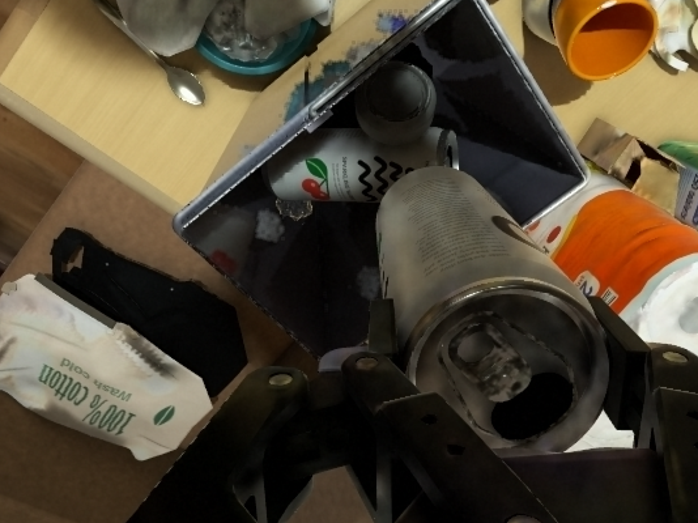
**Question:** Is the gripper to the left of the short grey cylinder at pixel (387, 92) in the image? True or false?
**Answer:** false

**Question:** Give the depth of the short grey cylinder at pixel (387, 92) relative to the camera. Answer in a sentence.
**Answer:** The depth is 15 inches.

